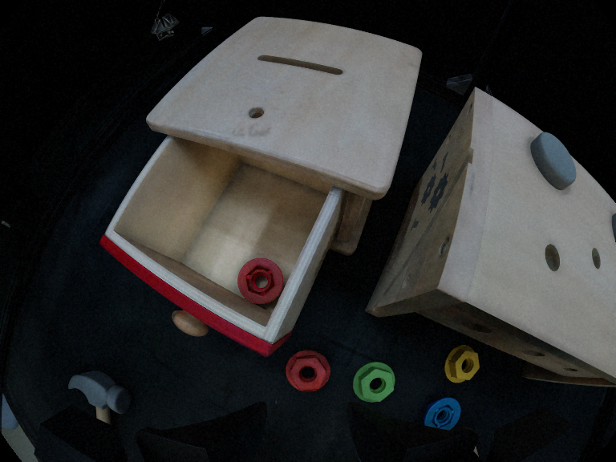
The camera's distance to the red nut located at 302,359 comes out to 17 centimetres.
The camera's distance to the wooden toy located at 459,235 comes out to 8 centimetres.
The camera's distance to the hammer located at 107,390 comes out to 14 centimetres.
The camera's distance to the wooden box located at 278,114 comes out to 12 centimetres.
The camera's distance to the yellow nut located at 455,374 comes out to 16 centimetres.
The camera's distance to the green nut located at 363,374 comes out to 17 centimetres.
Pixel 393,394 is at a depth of 17 centimetres.
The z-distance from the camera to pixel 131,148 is 25 centimetres.
